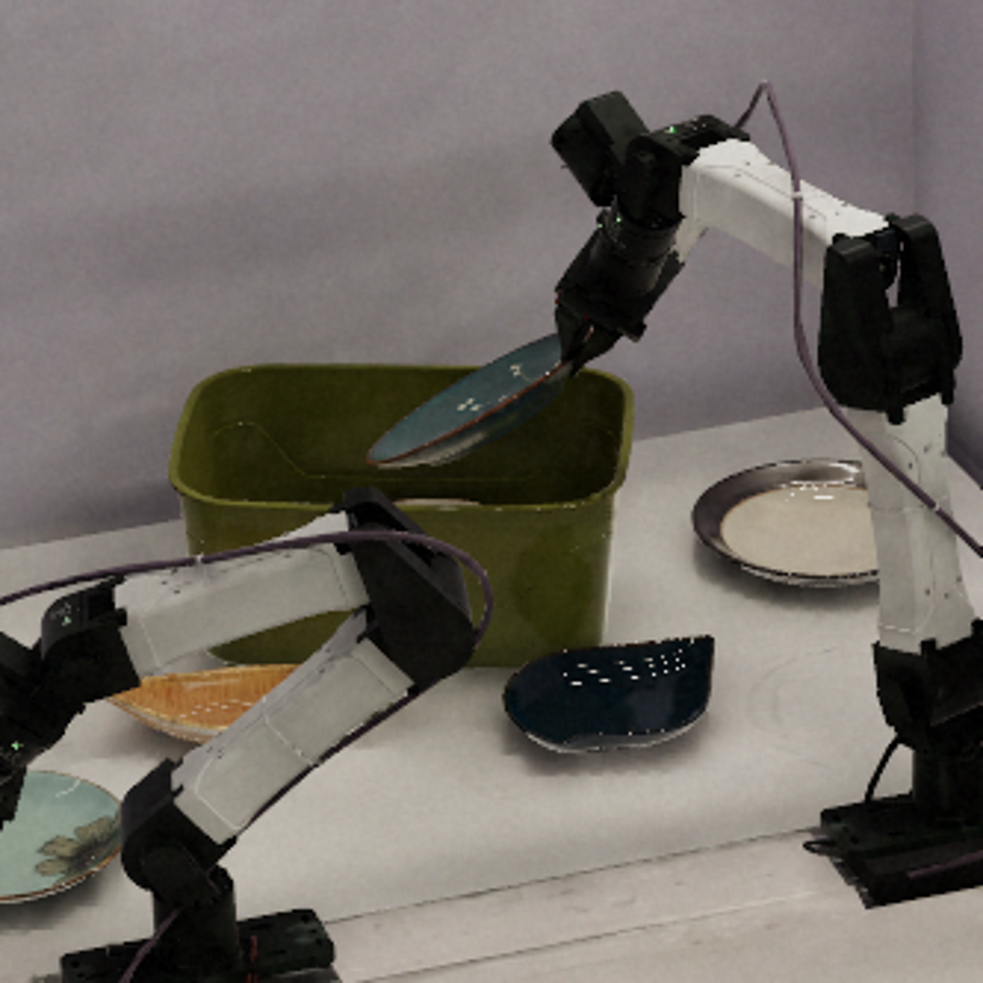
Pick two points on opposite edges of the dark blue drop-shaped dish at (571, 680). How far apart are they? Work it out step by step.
True size ≈ 17.3 cm
Edge pixels: (504, 709), (711, 687)
Size in the image = √((711 - 504)² + (709 - 687)²) = 208 px
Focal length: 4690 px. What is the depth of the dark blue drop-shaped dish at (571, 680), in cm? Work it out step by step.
Distance = focal length · true size / size in the image = 4690 · 17.3 / 208 = 390.1 cm
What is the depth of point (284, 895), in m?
3.642
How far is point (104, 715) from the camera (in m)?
3.906
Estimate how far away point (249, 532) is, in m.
3.880
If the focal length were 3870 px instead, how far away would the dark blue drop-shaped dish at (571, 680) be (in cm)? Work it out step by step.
Distance = focal length · true size / size in the image = 3870 · 17.3 / 208 = 321.9 cm
